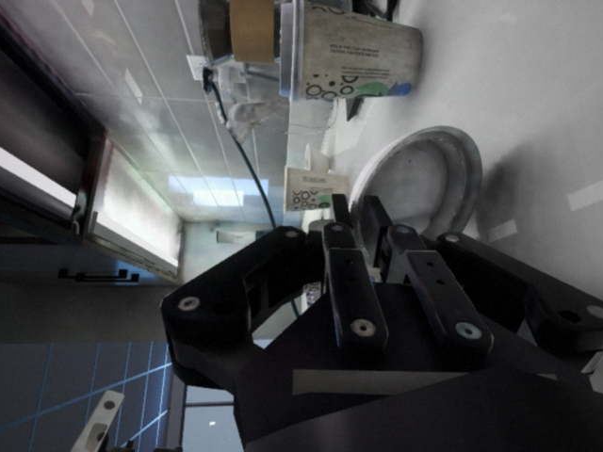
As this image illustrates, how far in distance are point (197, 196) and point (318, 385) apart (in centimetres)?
141.5

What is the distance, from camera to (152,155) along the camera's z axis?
1.07 metres

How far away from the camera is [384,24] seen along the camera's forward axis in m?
0.28

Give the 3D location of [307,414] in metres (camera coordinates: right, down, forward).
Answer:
(0.001, 0.037, 0.063)

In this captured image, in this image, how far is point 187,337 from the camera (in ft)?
0.28

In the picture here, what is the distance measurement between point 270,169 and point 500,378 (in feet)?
3.73

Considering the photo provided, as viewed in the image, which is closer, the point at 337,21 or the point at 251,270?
the point at 251,270

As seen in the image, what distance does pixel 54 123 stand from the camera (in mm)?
758

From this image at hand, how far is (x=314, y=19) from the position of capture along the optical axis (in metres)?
0.26

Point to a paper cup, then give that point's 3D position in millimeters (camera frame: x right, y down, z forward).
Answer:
(328, 67), at (23, -135, 273)

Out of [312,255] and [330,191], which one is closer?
[312,255]

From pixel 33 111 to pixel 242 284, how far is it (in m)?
0.85

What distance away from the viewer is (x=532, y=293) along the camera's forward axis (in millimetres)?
96

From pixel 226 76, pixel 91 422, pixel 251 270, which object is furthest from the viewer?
pixel 226 76

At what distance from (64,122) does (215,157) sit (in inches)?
15.74

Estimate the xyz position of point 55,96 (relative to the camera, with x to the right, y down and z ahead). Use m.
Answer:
(-0.540, -0.285, 0.728)

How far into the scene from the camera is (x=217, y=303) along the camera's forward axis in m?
0.09

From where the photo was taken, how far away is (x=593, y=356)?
0.280 feet
